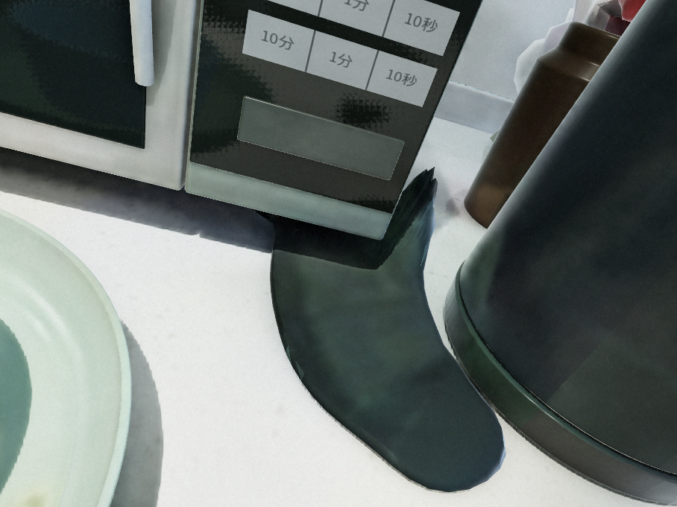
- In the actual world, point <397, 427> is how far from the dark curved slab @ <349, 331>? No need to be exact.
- 5 cm
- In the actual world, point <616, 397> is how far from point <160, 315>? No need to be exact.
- 17 cm
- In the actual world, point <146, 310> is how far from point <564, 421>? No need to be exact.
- 17 cm
